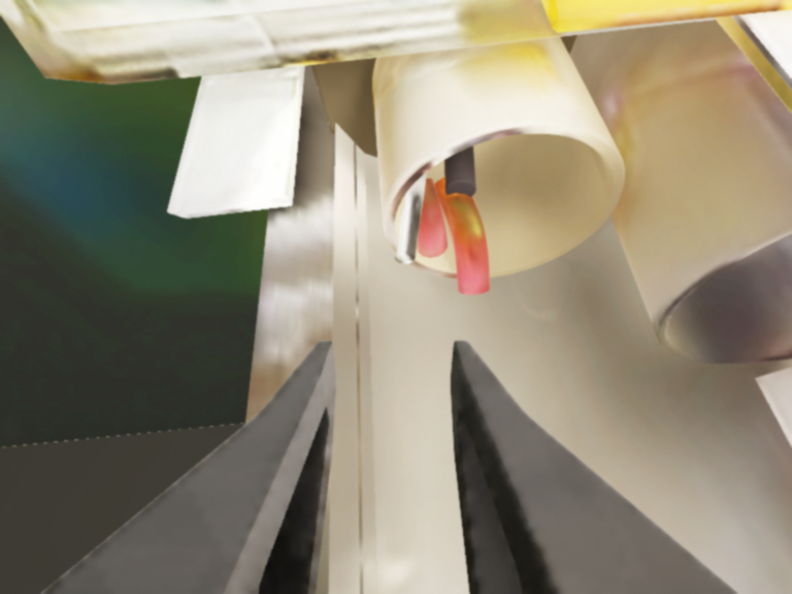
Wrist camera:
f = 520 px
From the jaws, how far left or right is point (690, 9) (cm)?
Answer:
For point (690, 9): 6.8 centimeters to the right.
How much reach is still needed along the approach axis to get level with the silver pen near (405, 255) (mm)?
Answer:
The silver pen near (405, 255): 55 millimeters.
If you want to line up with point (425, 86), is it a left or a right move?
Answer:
Should be right.
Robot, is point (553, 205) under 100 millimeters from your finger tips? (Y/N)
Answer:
N.
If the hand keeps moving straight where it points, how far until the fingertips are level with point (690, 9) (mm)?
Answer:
Point (690, 9): 48 millimeters.
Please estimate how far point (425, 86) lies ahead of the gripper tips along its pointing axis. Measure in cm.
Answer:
Point (425, 86) is 10.4 centimeters ahead.
